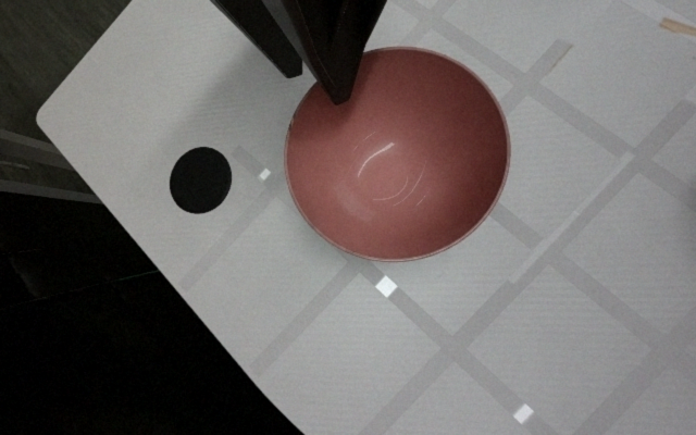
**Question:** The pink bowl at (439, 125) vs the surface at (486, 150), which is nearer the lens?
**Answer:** For the pink bowl at (439, 125) versus the surface at (486, 150), closer to the camera is the surface at (486, 150).

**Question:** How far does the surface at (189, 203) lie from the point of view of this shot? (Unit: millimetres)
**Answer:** The estimated depth of the surface at (189, 203) from the camera is 194mm.

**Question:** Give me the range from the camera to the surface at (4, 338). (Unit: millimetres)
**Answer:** Judging by eye, the surface at (4, 338) is 285mm from the camera.

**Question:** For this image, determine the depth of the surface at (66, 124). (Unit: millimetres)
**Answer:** The picture puts the surface at (66, 124) at a depth of 224mm.

